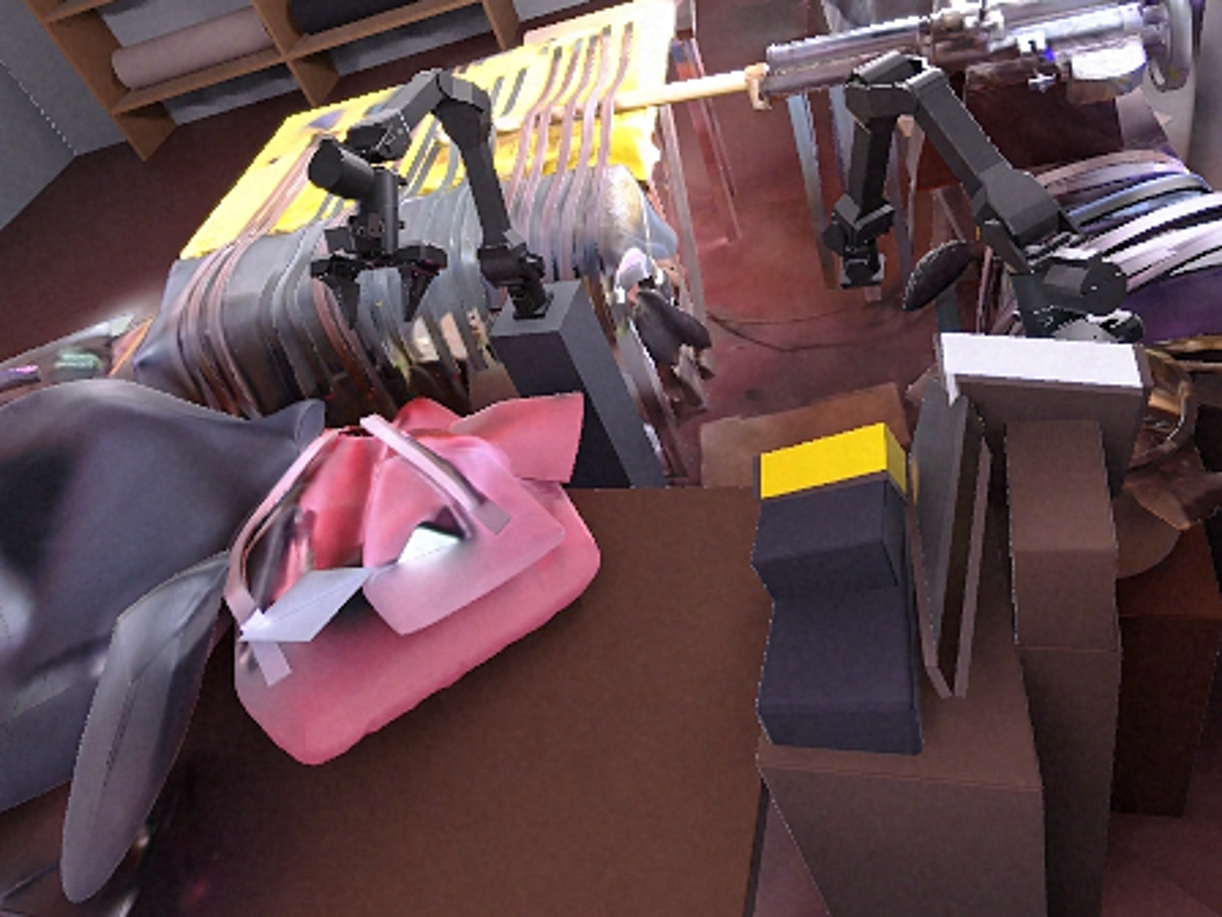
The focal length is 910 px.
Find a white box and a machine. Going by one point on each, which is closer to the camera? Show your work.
White box: at (1122, 369), depth: about 86.4 cm
Machine: at (1032, 39), depth: about 145.6 cm
Depths: 86.4 < 145.6
Closer: white box
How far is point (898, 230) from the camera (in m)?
2.187
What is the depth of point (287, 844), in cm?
110.6
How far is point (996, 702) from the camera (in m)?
0.865
